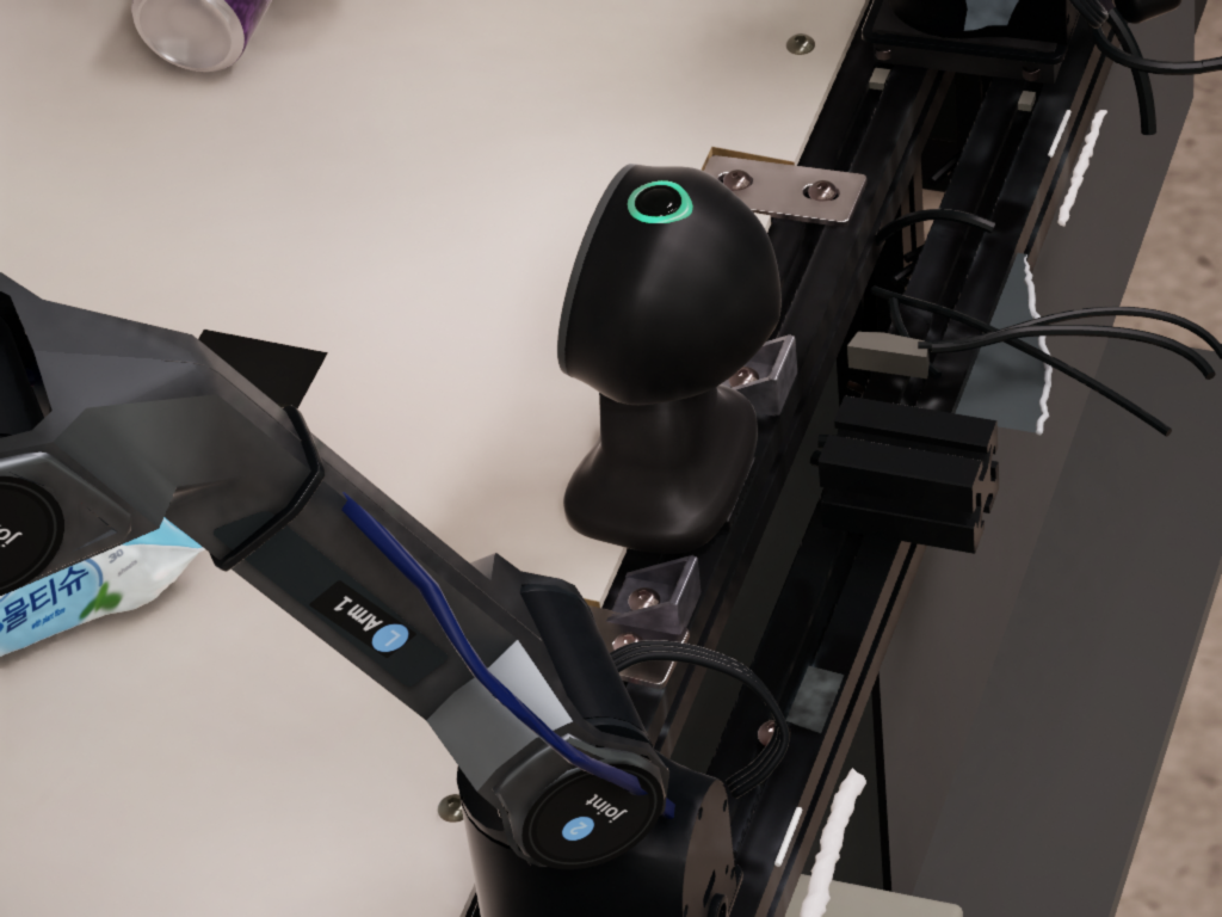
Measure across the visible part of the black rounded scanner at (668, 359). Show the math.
Real span ≈ 7.4 cm
Endpoints: (557, 342), (738, 370)
Span in the image = √((738 − 557)² + (370 − 342)²) = 183 px
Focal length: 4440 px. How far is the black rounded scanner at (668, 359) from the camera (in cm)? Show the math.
Distance from the camera = focal length × real span / span in the image = 4440 × 7.4 / 183 = 179.5 cm
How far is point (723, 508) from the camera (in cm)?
183.4
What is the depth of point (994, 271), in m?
1.945
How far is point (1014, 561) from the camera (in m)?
2.188
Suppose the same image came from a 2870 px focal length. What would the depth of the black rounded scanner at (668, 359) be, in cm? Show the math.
Distance from the camera = focal length × real span / span in the image = 2870 × 7.4 / 183 = 116.1 cm
